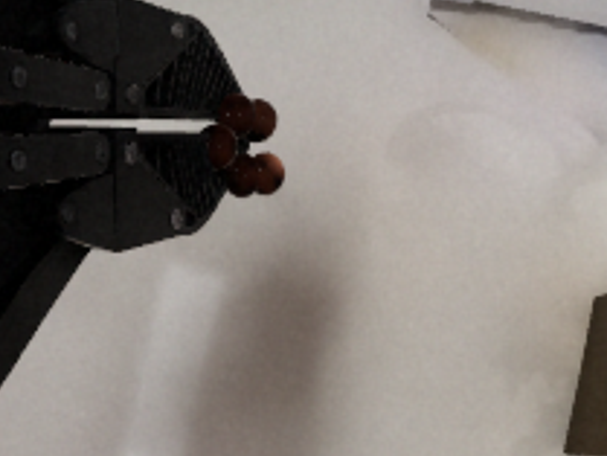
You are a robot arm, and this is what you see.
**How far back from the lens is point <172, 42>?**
15.3 cm

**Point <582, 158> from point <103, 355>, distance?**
26.4 cm

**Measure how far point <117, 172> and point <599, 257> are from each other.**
27.0 cm

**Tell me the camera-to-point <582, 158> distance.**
34.4 cm

